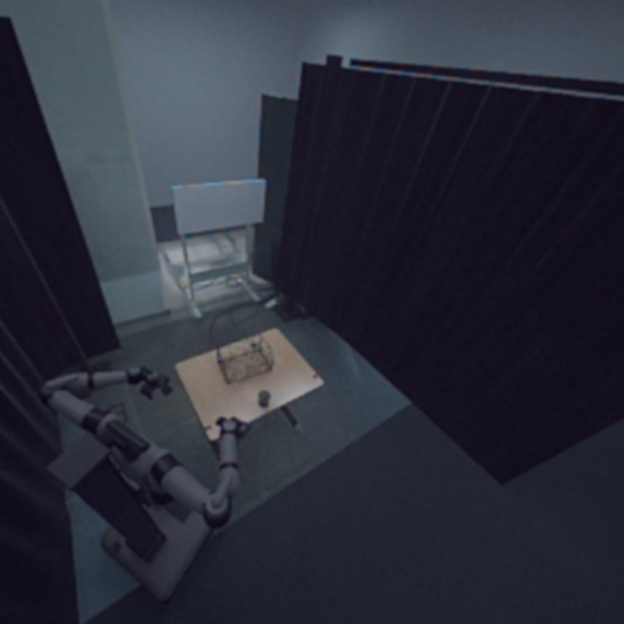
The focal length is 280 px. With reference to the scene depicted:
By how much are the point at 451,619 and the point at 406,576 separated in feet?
0.860

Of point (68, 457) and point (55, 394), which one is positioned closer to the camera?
point (68, 457)

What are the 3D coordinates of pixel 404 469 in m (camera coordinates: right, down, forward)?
(0.662, 1.176, 2.165)

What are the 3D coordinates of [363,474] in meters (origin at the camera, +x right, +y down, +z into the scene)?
(0.354, 1.179, 2.066)

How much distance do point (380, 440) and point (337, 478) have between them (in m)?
0.496

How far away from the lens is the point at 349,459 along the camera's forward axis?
2125 mm

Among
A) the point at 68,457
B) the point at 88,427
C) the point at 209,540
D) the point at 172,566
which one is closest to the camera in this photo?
the point at 68,457

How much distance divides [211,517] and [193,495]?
0.291 ft

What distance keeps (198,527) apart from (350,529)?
0.947 metres

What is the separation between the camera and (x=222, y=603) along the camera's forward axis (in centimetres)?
136.3

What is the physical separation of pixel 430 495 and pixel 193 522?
5.250ft

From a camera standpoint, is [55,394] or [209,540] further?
[209,540]

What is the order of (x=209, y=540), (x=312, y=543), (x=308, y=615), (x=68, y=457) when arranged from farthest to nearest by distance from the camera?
(x=312, y=543) → (x=209, y=540) → (x=308, y=615) → (x=68, y=457)

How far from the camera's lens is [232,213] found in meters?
2.646

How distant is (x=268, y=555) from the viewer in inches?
61.70

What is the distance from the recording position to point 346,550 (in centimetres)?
168.4

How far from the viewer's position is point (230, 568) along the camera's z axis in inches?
58.21

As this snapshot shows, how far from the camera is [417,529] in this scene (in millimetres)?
1872

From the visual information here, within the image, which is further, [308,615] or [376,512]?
[376,512]

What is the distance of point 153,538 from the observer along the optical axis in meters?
1.255

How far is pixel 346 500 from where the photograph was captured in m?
1.902

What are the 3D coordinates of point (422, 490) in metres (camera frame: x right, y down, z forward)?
(0.757, 1.271, 2.075)

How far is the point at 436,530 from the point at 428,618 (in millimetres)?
453
